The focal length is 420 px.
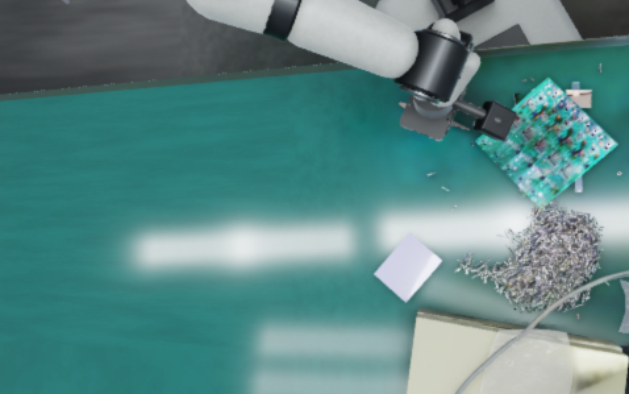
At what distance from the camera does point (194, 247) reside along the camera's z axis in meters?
0.806

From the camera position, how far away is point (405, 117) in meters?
0.584

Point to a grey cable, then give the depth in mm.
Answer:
[482,368], 572 mm

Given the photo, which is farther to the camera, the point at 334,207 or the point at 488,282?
the point at 334,207

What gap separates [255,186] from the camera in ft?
2.543

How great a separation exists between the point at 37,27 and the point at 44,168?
1358 millimetres

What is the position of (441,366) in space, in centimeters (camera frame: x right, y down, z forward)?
(18.9, 25.2, 61.5)

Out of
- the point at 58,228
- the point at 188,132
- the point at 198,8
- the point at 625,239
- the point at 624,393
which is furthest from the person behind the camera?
the point at 58,228

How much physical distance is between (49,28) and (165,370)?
5.650 ft

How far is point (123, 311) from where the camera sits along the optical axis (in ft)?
2.772

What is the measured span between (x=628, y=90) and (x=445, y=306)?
43.6 centimetres

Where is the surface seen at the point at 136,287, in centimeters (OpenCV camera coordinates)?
(-34.0, 17.4, 83.8)

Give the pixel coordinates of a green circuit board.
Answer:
(530,136)

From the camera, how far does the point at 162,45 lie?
1.725 m

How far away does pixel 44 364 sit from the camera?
89.2 cm

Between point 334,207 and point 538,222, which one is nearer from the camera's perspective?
point 538,222

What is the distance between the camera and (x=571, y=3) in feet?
4.266

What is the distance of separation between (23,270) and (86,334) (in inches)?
7.75

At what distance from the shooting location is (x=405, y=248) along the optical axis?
69.0 cm
